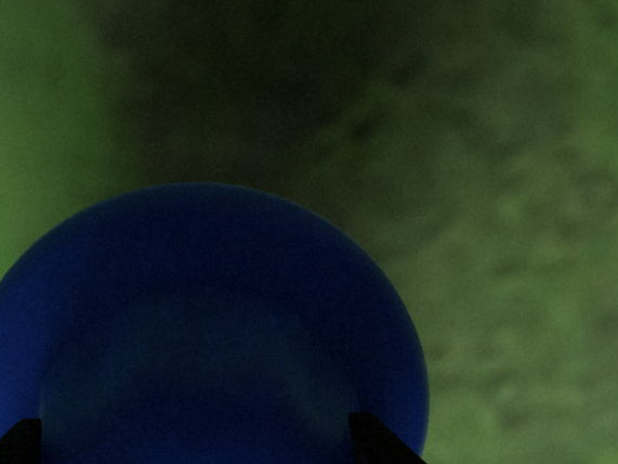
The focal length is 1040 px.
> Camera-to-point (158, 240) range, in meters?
0.113 meters
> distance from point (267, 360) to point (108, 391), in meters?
0.016 meters
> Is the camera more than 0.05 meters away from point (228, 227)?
yes
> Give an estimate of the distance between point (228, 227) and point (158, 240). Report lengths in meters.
0.008 meters
